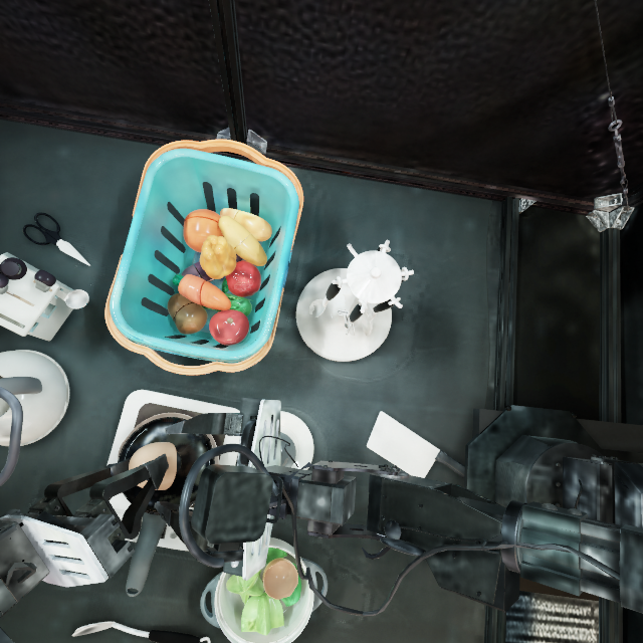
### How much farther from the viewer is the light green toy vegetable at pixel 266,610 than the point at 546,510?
~23.3 centimetres

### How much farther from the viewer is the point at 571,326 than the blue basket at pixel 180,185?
~11.6 centimetres

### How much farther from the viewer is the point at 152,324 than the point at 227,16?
~13.1 centimetres

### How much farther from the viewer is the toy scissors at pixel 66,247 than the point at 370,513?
~24.8 centimetres

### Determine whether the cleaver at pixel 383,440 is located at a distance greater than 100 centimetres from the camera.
no

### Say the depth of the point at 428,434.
~61.9 centimetres

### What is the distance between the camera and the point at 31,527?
~31.7 centimetres

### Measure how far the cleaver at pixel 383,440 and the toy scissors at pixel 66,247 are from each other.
~51.7 centimetres

